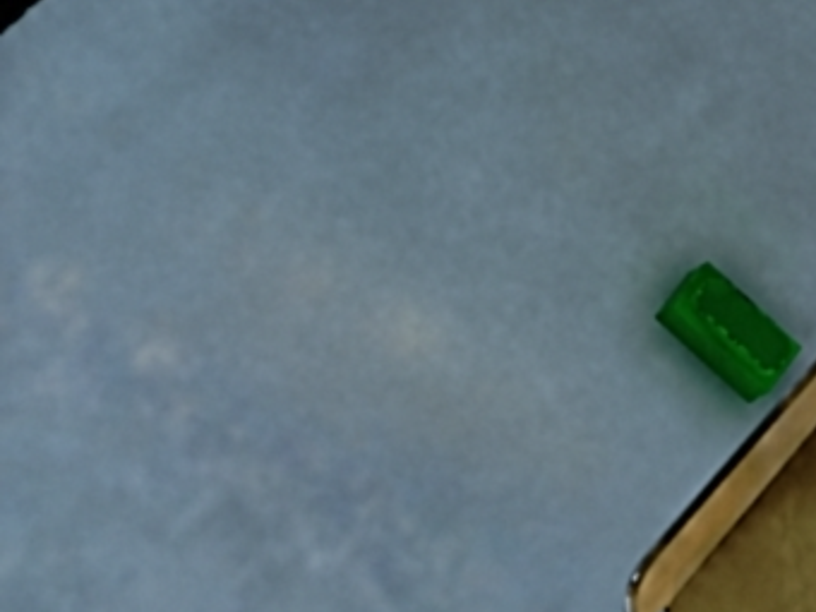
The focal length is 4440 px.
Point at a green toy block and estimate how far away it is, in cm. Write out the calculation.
Location: (762, 349)
Edge pixels: (677, 285), (779, 379)
Size in the image = √((779 - 677)² + (379 - 285)²) = 139 px
Real size ≈ 3.3 cm
Depth = focal length × real size / size in the image = 4440 × 3.3 / 139 = 105.4 cm
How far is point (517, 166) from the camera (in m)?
1.05
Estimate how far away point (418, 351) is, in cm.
103.0
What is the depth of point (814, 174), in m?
1.09
